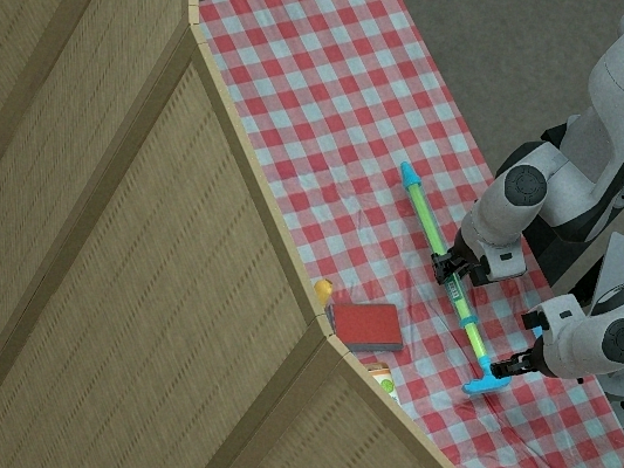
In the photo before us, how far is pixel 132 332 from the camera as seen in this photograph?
3893 millimetres

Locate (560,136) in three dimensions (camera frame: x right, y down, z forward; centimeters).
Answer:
(43.5, -17.1, 477.0)

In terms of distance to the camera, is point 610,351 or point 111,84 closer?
point 111,84

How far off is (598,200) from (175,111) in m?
0.950

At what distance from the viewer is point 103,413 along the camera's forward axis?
4069 mm

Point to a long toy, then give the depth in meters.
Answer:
[492,384], 4.468 meters

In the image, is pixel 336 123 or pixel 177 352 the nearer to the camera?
pixel 177 352

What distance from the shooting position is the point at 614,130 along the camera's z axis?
4.204 meters

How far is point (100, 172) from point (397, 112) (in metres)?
0.977

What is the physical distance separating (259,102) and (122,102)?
0.859 meters

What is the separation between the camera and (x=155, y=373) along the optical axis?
12.648ft

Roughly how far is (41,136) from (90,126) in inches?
12.25

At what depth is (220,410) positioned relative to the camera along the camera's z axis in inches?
144.87

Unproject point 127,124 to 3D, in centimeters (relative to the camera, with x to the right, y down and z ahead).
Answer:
(-25.4, -15.0, 373.2)

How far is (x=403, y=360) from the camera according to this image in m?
4.498

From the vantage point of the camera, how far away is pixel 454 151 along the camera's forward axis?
4717 millimetres

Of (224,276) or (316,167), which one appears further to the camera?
(316,167)

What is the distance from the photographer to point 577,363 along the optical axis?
418.6 cm
